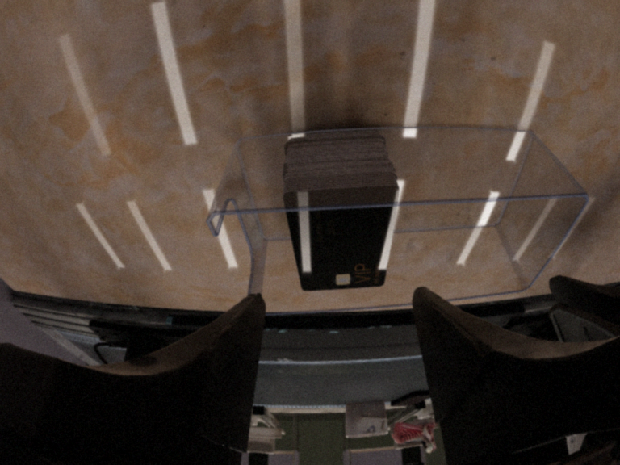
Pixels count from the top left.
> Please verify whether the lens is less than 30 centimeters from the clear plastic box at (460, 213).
Yep.
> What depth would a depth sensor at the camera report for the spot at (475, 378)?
Around 7.1 centimeters.
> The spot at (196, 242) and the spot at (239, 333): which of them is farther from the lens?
The spot at (196, 242).
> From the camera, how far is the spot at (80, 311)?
Around 36.6 centimeters.
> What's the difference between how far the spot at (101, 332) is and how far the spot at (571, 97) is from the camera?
Around 23.8 centimeters.
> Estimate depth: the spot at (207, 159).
Around 18.5 centimeters.
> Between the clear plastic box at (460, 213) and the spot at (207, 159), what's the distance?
Around 18.3 centimeters.
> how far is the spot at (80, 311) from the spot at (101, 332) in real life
Around 4.5 centimeters.
